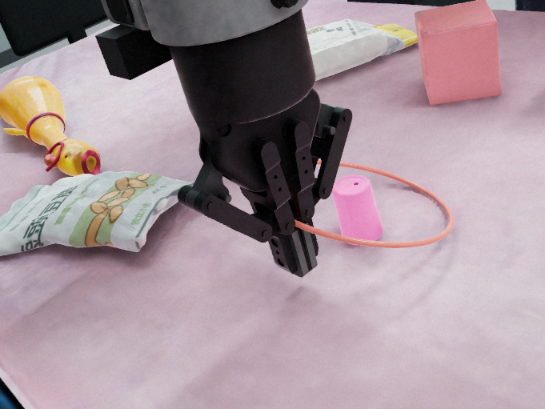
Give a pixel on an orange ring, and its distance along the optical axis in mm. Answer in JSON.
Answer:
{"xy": [451, 221], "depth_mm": 468}

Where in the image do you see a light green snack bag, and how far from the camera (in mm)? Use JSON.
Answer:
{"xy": [83, 212], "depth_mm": 572}

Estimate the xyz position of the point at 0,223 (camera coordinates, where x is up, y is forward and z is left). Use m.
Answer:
(-0.018, 0.624, 0.250)

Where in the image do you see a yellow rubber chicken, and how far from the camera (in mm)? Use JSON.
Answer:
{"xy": [19, 110], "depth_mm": 793}

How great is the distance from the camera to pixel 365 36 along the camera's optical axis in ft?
2.476

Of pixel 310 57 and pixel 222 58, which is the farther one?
pixel 310 57

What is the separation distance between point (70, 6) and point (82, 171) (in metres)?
1.426

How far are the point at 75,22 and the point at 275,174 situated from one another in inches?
68.70

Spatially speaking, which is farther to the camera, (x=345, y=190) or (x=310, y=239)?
(x=345, y=190)

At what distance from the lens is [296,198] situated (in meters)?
0.421

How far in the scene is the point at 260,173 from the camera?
39.3 centimetres

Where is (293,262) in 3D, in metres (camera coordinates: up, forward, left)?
(-0.038, 0.440, -0.014)

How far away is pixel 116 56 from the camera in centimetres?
39.4

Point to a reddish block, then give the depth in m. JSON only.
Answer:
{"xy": [454, 38], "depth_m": 0.604}

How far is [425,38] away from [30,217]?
0.388 meters

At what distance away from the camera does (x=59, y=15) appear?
192.8 centimetres

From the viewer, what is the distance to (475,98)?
632mm

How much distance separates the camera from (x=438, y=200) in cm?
50.4

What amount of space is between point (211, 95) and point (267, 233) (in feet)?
0.314

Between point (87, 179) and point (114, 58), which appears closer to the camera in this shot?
point (114, 58)

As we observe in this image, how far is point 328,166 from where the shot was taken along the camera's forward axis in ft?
1.412
